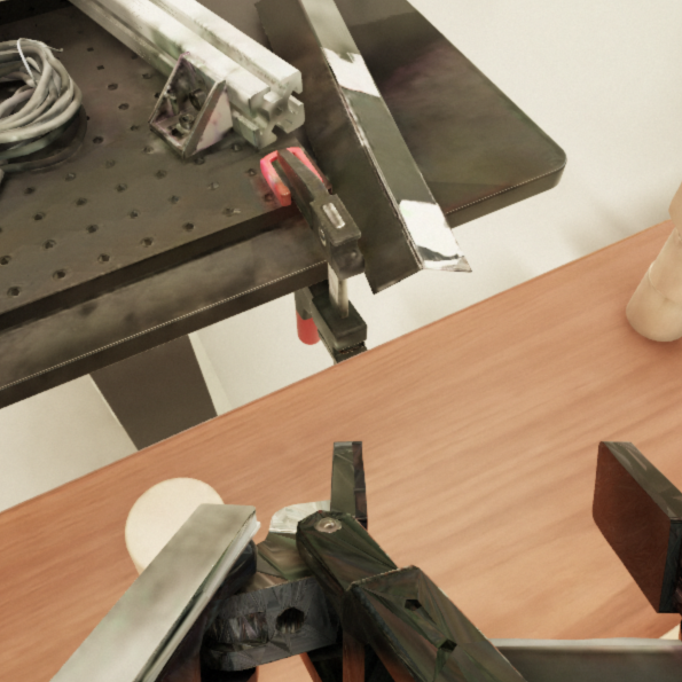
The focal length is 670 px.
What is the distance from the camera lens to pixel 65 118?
1.346 ft

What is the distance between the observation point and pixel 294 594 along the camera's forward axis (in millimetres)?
112

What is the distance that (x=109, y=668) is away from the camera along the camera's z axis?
0.08 metres

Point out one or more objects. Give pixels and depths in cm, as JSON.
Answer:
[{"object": "short wooden cylinder", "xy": [674, 318], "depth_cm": 29.6}, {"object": "coiled grey cable", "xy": [53, 77], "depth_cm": 43.1}]

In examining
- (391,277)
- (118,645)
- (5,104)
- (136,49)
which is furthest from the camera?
(136,49)

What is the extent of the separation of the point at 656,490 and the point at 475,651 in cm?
7.3

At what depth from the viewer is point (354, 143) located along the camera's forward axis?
423 mm

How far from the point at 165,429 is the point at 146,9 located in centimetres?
34.0

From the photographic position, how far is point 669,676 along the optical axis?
0.09m

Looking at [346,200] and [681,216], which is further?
[346,200]

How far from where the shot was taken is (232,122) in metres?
0.43

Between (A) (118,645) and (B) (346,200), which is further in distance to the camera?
(B) (346,200)

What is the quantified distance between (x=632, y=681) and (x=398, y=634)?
31 mm

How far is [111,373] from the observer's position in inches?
20.05

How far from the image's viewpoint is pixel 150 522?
0.21 meters

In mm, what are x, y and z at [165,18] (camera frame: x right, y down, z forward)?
(-115, -212, 440)

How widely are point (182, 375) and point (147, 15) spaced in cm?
26.7

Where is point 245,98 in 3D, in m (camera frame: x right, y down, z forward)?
(-0.056, -0.144, 0.397)
